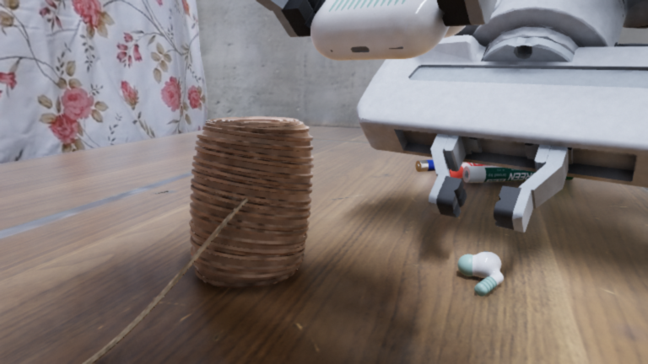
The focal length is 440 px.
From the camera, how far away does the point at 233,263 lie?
0.23 meters

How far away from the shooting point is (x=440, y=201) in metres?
0.25

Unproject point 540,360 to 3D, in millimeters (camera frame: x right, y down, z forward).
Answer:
(85, 70, 175)

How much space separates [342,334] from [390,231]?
0.459 ft

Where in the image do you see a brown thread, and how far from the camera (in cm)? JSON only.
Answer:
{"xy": [232, 189], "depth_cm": 22.3}

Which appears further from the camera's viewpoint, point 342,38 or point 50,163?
point 50,163

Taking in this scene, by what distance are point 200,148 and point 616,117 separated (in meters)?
0.21

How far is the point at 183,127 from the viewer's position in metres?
0.92

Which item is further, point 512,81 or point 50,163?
point 50,163

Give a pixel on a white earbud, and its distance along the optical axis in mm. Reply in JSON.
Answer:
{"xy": [489, 271], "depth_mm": 239}

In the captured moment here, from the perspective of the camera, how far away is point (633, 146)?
21.4 cm

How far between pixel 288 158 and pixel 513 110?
0.436 ft

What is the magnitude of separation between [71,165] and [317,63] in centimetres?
60.3

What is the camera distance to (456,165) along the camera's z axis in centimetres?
27.6

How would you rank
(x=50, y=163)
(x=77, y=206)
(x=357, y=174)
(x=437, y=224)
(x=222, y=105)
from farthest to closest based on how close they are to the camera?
(x=222, y=105) → (x=50, y=163) → (x=357, y=174) → (x=77, y=206) → (x=437, y=224)

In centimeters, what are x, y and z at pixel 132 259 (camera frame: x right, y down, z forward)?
(-11.7, 4.7, 26.9)

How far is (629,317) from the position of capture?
8.14 inches

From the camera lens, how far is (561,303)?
0.718 feet

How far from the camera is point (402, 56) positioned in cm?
16.7
